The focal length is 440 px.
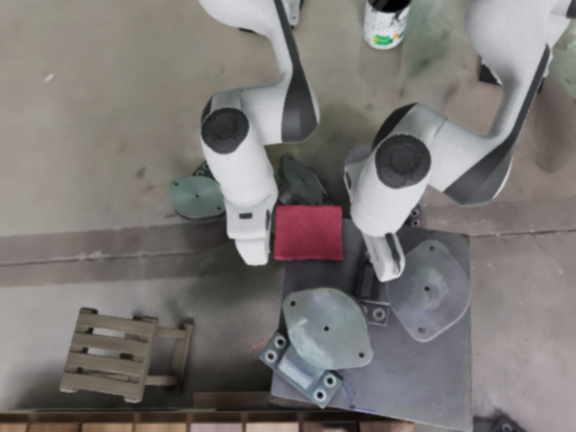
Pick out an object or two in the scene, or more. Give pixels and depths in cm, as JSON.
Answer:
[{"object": "low slatted seat", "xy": [136, 356], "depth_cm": 90.8}, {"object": "grey bracket", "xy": [328, 314], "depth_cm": 74.6}]

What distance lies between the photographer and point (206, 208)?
1.160m

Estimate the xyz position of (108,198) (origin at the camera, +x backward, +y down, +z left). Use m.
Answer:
(-1.291, -0.051, 0.527)

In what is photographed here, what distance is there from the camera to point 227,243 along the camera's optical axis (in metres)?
1.218

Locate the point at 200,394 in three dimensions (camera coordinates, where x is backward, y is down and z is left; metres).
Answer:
(-1.097, 0.445, 0.217)

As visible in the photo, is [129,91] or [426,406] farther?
[129,91]

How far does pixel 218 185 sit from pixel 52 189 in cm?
52.5

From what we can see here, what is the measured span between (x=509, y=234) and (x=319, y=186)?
51.6cm

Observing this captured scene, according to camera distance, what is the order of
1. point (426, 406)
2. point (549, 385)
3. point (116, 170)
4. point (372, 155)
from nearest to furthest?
point (372, 155) < point (426, 406) < point (549, 385) < point (116, 170)

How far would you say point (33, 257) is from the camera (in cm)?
125.8

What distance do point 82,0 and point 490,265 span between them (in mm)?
1562

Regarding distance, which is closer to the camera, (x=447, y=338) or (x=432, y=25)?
(x=447, y=338)

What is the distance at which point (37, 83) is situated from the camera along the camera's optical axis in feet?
4.711

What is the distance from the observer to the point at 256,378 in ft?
3.632

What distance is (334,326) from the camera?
29.21 inches

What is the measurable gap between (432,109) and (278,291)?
0.693 meters

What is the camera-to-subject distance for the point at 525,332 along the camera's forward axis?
1081 mm

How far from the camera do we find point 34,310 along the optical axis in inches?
47.71
